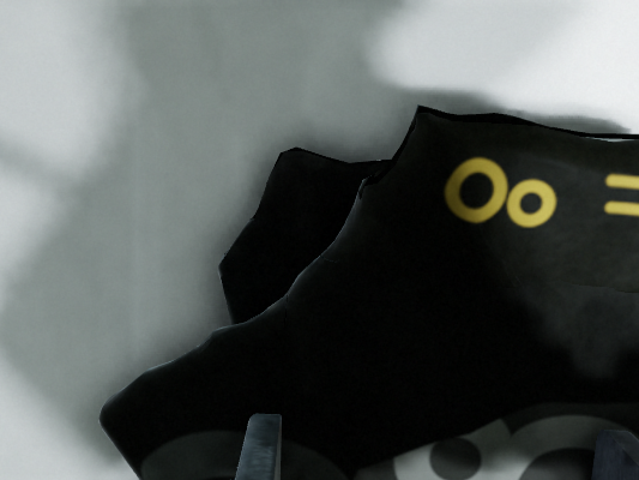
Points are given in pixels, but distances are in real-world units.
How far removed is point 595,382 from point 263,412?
72 mm

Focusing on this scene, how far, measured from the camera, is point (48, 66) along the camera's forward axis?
174mm

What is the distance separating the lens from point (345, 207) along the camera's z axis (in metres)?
0.17

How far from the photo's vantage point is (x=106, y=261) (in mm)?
182

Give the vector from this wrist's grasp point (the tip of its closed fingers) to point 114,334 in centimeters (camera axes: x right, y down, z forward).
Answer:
(-7.7, -2.4, 1.9)

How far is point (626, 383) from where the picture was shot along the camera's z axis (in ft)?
0.52

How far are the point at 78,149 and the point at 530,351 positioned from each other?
0.11 m

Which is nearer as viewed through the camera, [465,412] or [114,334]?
[465,412]

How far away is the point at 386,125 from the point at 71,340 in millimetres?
95

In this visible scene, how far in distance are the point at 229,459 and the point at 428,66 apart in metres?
0.10

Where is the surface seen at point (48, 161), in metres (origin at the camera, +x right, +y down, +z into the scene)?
(-0.065, -0.019, 0.178)

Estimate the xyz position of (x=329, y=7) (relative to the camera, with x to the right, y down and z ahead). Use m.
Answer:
(0.002, -0.054, 0.172)

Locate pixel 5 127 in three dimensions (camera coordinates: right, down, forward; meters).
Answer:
(-0.075, -0.027, 0.176)

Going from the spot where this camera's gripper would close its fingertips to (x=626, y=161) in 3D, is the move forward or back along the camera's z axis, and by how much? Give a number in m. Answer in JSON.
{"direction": "back", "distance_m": 0.021}

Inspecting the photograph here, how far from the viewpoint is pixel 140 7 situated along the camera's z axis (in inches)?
6.75

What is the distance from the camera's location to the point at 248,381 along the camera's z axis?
16.0cm

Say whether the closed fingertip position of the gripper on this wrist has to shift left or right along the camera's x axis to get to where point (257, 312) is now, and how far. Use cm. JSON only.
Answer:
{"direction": "left", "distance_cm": 4.0}

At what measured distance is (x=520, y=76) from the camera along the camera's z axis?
0.573ft

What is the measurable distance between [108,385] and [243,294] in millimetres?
47

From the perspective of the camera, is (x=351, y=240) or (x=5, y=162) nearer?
(x=351, y=240)

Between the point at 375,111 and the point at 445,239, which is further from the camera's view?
the point at 375,111

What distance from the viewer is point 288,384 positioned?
16.2cm

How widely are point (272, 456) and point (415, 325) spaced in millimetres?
41

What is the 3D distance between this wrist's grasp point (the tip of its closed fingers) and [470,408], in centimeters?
1.5

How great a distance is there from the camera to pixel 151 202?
179 millimetres
